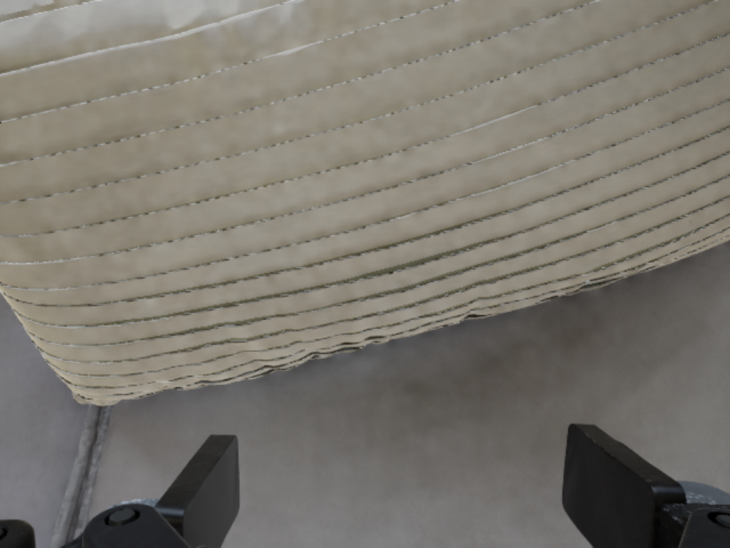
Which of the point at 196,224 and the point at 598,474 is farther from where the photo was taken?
the point at 196,224

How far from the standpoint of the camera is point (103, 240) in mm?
171

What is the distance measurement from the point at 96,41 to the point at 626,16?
0.508 ft

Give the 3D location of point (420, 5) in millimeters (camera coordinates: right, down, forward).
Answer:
(15, -75, 139)

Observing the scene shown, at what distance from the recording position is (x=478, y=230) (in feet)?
0.597

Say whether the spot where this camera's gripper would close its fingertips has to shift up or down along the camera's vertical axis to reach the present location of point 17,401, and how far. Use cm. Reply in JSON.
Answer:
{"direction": "down", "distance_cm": 3.2}

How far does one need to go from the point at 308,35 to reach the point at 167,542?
0.127 m

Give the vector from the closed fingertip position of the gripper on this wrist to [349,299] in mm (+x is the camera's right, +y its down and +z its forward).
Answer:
(-15, -39, 58)

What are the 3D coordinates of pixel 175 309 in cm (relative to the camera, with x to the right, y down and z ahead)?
(-7.4, 1.4, 19.4)

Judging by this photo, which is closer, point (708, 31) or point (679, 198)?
point (708, 31)

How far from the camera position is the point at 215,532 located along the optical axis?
10.7cm

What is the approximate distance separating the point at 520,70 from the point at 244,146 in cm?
8.8

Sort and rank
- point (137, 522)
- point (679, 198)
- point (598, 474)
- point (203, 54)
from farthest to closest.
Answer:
point (679, 198) > point (203, 54) > point (598, 474) > point (137, 522)

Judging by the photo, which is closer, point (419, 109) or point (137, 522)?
point (137, 522)

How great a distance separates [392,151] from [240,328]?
0.317 feet

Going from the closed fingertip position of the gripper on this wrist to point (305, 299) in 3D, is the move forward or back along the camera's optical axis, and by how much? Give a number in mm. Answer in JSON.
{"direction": "forward", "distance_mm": 53}

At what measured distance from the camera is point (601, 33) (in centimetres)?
14.9

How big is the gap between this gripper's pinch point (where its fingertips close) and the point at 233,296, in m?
0.088

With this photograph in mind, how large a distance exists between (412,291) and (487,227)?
1.52 inches

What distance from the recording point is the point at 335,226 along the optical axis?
0.172 meters

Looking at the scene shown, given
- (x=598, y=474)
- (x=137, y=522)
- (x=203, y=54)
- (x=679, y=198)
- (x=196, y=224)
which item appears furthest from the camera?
(x=679, y=198)

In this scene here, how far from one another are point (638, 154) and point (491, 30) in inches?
3.02

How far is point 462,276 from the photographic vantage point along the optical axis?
7.80 inches

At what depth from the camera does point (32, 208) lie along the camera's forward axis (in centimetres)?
16.4

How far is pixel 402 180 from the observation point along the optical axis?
0.541 feet

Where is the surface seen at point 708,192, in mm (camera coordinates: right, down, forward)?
(140, -33, 202)

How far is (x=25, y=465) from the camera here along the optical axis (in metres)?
0.304
